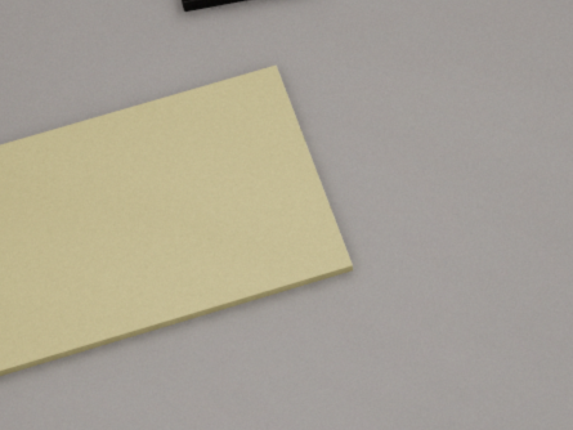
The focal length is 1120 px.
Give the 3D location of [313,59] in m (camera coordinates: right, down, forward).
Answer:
(0.022, -0.128, 0.924)

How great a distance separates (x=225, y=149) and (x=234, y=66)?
0.096 meters

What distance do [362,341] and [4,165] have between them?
328 mm

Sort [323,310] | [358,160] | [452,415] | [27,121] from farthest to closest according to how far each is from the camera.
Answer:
[27,121]
[358,160]
[323,310]
[452,415]

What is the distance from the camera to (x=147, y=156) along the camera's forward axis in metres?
0.874

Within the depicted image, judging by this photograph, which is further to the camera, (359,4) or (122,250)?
(359,4)

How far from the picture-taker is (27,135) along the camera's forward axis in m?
0.913

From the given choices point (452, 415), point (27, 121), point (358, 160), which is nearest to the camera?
point (452, 415)

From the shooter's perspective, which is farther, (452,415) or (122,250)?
(122,250)

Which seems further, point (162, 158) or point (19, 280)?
point (162, 158)

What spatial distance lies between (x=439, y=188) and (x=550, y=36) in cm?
17.7

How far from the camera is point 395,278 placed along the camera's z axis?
0.786 metres

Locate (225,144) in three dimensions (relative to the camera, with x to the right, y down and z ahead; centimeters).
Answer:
(-4.7, -5.4, 87.1)

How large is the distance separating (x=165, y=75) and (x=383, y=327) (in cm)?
30.7

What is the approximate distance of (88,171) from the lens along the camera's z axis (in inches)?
34.34

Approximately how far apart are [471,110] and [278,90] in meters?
0.153

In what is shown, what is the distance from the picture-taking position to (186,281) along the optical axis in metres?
0.798

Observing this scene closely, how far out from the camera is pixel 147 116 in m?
0.899

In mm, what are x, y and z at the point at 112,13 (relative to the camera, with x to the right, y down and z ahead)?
(-153, -178, 989)

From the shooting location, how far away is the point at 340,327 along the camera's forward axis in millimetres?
768

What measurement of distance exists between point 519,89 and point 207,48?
26.1 cm

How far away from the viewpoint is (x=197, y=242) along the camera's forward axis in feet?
2.682

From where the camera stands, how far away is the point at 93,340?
77.8 centimetres
